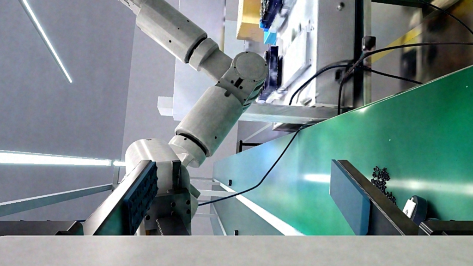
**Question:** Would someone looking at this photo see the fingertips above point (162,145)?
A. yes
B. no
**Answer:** B

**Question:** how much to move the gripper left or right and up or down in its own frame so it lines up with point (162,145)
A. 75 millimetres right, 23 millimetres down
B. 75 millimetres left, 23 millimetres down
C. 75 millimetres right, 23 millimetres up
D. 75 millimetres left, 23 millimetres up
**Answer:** B

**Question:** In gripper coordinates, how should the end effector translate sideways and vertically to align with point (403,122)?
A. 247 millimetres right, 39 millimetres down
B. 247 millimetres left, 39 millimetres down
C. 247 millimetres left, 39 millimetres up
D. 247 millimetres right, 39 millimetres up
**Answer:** A

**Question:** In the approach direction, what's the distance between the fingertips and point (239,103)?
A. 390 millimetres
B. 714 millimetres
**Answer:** A

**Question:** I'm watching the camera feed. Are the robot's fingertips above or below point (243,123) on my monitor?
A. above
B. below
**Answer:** B

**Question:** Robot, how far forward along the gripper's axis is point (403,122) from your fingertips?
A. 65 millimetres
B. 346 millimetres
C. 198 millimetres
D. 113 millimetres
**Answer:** B

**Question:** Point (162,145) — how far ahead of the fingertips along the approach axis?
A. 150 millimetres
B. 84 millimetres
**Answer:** A

